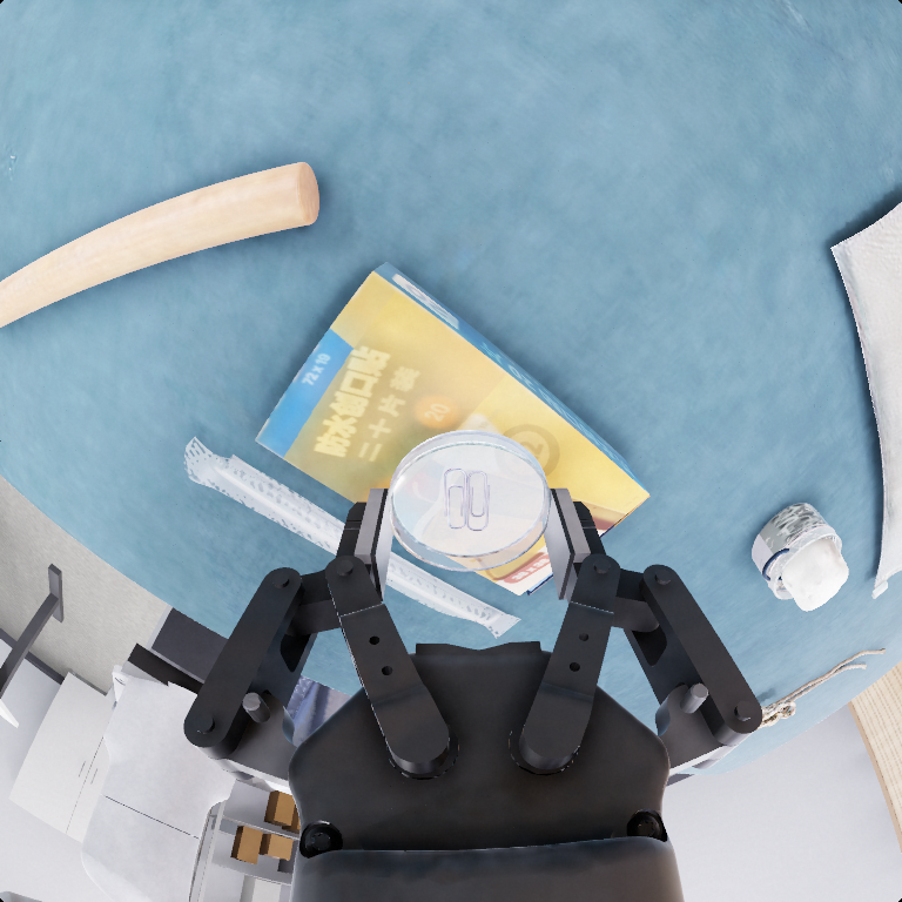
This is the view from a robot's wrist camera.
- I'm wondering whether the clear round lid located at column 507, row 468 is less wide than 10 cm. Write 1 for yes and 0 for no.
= 1
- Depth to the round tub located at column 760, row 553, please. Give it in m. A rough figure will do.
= 0.23
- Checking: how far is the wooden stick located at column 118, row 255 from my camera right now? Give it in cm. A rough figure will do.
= 13
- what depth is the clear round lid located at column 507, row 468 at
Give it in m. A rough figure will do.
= 0.16
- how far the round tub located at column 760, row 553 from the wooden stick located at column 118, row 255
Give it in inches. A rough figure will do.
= 15
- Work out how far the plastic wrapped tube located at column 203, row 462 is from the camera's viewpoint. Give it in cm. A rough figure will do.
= 20
